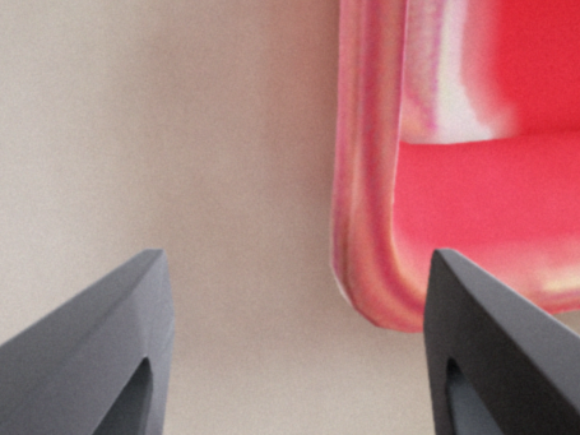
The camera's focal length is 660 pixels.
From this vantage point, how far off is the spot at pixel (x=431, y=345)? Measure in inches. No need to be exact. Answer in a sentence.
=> The depth of the spot at pixel (x=431, y=345) is 4 in.
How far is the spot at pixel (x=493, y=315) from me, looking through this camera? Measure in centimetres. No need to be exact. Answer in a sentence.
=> Along the camera's viewing axis, the spot at pixel (x=493, y=315) is 6 cm out.
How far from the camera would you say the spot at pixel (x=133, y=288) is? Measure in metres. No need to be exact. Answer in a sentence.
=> The range from the camera to the spot at pixel (x=133, y=288) is 0.07 m.
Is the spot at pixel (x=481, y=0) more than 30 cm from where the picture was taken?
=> No
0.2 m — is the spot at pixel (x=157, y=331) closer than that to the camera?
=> Yes
